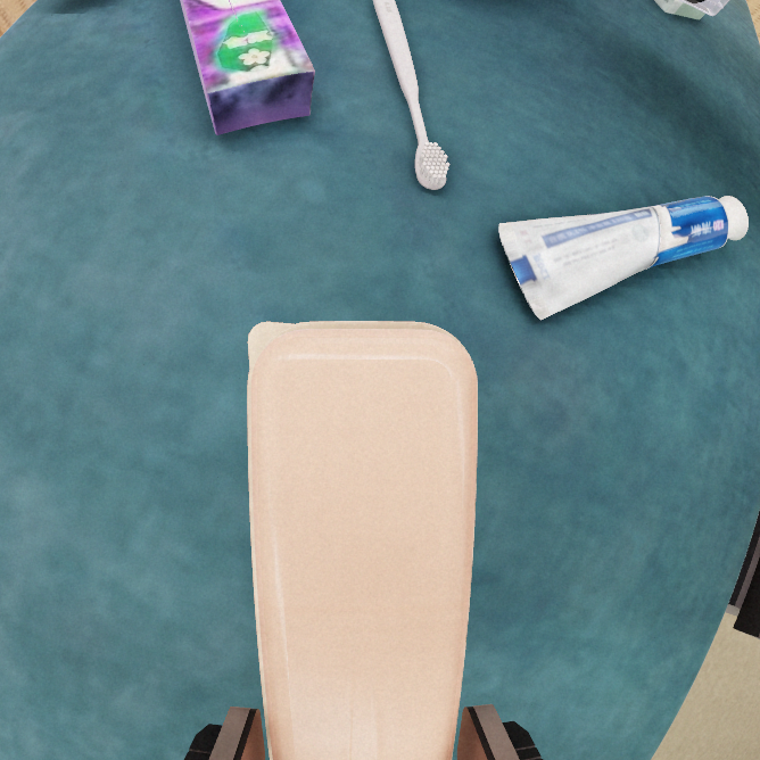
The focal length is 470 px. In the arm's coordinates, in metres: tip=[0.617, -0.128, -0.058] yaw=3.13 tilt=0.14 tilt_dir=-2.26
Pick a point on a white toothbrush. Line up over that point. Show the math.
White toothbrush: at (388, 17)
Going straight down, the gripper lands at: (356, 718)
Offset right in the picture ≈ 0.033 m
Offset up in the picture ≈ 0.359 m
Picture right, in the arm's axes = (cos(yaw), sin(yaw)) = (cos(3.13), sin(3.13)) = (-1.000, 0.012)
Picture up, in the arm's axes = (-sin(yaw), cos(yaw)) = (-0.012, -1.000)
Move = offset right × picture right + offset up × picture up = 0.033 × (-1.000, 0.012) + 0.359 × (-0.012, -1.000) = (-0.037, -0.359) m
Goal = tip + move = (0.617, -0.128) + (-0.037, -0.359) = (0.580, -0.487) m
Length of the move = √((-0.037)² + (-0.359)²) = 0.361 m
Lined up before the move (within 0.02 m)? 0.361 ≥ 0.02, so no
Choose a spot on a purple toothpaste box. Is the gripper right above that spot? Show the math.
Purple toothpaste box: at (236, 50)
Going straight down, the gripper lands at: (356, 718)
Offset right in the picture ≈ -0.056 m
Offset up in the picture ≈ 0.281 m
Picture right, in the arm's axes = (cos(yaw), sin(yaw)) = (cos(3.13), sin(3.13)) = (-1.000, 0.012)
Picture up, in the arm's axes = (-sin(yaw), cos(yaw)) = (-0.012, -1.000)
Move = offset right × picture right + offset up × picture up = -0.056 × (-1.000, 0.012) + 0.281 × (-0.012, -1.000) = (0.053, -0.282) m
Goal = tip + move = (0.617, -0.128) + (0.053, -0.282) = (0.670, -0.410) m
Length of the move = √(0.053² + (-0.282)²) = 0.287 m
Lined up (within 0.02 m)? 0.287 ≥ 0.02, so no
